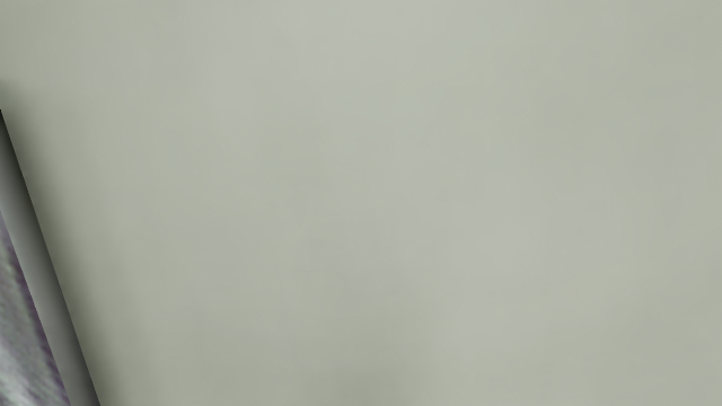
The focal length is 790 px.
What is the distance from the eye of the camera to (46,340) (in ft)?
0.402

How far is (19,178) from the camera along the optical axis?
4.77 inches

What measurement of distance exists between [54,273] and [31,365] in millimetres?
15

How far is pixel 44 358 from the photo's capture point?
0.407 ft

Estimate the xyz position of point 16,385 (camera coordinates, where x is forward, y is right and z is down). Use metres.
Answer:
(0.126, -0.055, 0.029)

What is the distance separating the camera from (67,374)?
129 millimetres

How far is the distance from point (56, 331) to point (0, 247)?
1.9 cm

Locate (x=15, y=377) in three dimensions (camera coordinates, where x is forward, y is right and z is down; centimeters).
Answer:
(12.6, -5.5, 2.8)

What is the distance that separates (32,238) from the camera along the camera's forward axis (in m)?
0.122

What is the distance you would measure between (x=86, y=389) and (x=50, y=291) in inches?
0.82

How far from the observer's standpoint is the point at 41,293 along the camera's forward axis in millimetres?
123

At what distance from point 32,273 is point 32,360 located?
15 millimetres

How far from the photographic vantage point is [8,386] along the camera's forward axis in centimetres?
12.6

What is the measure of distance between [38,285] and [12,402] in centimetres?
2.1

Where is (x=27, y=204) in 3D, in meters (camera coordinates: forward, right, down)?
(0.123, -0.052, 0.000)

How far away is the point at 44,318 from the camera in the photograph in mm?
123

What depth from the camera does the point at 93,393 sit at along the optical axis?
140 millimetres
